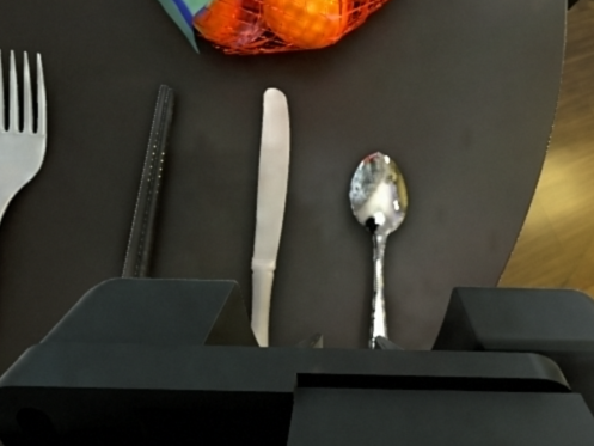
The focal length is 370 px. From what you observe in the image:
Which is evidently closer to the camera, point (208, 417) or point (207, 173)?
point (208, 417)

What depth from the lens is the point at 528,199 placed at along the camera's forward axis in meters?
0.22

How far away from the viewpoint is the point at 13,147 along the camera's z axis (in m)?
0.22

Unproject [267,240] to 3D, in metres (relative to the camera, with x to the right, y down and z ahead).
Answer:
(-0.014, 0.008, 0.213)

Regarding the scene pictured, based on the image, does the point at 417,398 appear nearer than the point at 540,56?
Yes

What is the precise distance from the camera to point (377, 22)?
23.2 cm

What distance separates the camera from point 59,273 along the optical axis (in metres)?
0.21

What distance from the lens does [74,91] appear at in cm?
22.4

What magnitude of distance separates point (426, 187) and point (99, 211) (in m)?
0.19

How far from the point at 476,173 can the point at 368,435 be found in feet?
0.73

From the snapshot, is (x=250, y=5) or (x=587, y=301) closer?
(x=587, y=301)

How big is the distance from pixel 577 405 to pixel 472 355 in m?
0.01

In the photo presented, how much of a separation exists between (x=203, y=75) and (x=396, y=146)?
0.13 m

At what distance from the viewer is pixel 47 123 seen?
0.728 feet

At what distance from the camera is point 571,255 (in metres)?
0.95

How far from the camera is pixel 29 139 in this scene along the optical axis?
217mm

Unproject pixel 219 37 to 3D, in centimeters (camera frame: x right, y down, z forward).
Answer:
(-4.2, -10.4, 20.3)

